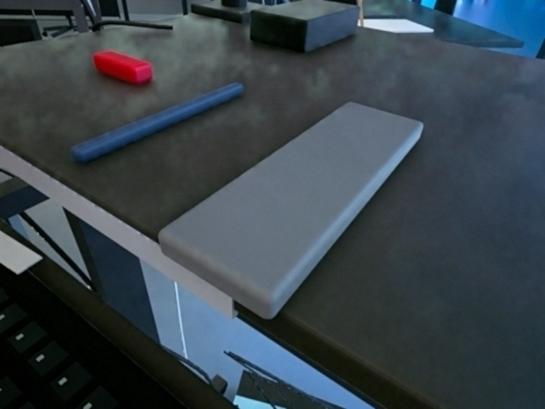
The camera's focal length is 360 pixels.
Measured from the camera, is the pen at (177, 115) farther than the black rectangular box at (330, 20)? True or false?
False
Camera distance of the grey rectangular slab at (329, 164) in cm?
Around 17 centimetres
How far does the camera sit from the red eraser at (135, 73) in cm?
Around 26 centimetres
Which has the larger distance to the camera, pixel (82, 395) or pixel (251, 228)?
Pixel (82, 395)
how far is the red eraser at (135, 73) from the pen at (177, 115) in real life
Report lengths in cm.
Around 7 centimetres
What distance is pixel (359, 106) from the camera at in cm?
Around 22 centimetres
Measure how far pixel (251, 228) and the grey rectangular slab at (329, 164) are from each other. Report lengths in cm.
Around 6 centimetres
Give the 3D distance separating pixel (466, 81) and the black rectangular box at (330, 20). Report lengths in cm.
Around 15 centimetres
